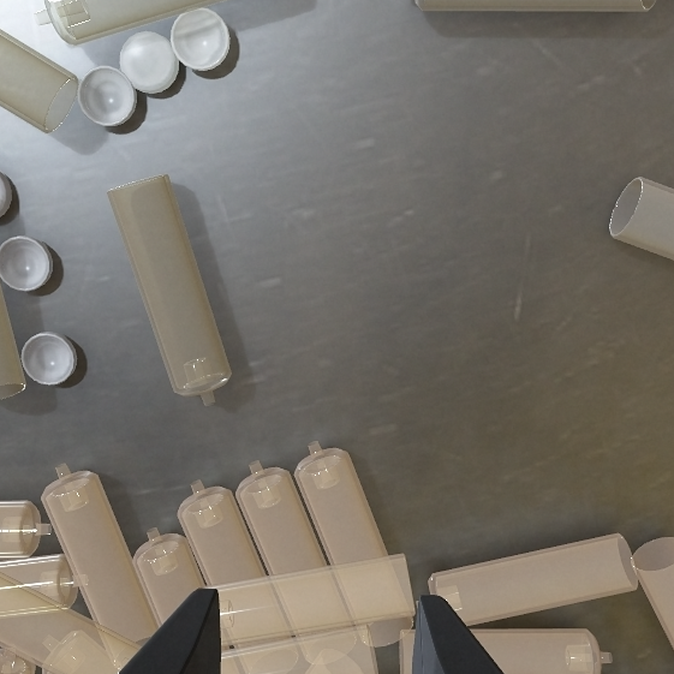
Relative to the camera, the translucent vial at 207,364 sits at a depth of 18.7 centimetres.
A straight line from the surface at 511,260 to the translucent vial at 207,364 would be 7.6 centimetres long.
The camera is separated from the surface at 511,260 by 19.7 centimetres.
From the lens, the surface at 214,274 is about 19.7 centimetres away.
